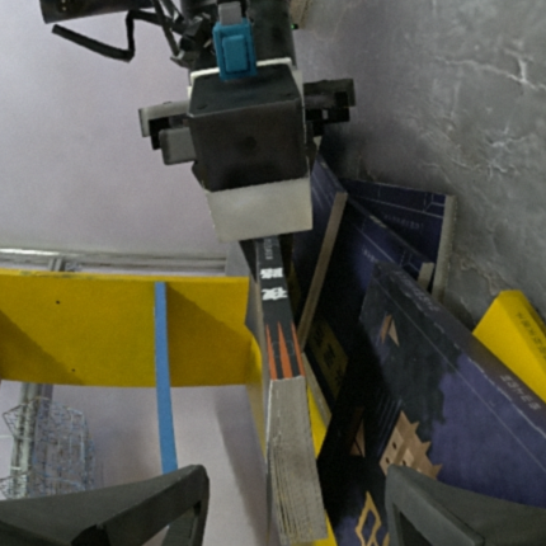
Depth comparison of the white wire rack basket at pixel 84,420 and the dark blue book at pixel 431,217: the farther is the white wire rack basket.
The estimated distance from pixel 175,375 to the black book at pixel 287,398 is 49.8 cm.
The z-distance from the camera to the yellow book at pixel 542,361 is 10.6 cm.
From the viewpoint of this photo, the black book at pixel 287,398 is 13.8 cm away.
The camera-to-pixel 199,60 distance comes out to 17.7 cm.
